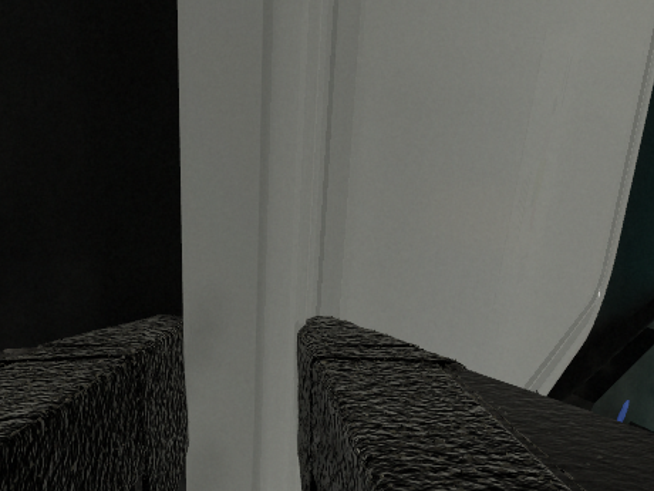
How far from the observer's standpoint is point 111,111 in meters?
0.101

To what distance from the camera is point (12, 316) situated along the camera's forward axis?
9.8 cm

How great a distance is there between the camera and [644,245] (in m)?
0.337

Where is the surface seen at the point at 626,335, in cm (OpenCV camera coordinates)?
(13.1, 3.9, 33.5)

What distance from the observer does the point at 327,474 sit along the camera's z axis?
6.0cm

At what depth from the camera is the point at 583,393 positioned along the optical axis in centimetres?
28.6

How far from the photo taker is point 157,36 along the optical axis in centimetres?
10.3

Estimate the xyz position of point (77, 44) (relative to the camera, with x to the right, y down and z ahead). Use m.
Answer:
(-0.032, -0.025, 0.094)

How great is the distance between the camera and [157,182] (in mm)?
111

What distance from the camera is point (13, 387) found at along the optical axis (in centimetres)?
5.7

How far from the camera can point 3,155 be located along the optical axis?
0.091 m

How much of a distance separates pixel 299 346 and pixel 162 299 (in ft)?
0.136

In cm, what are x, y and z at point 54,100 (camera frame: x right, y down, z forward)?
(-3.5, -1.8, 9.4)

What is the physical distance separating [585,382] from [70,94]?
24.9 centimetres

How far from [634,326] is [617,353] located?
0.031 meters

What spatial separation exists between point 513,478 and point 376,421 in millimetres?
12

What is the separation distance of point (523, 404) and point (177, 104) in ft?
0.240

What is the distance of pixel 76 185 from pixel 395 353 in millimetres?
53
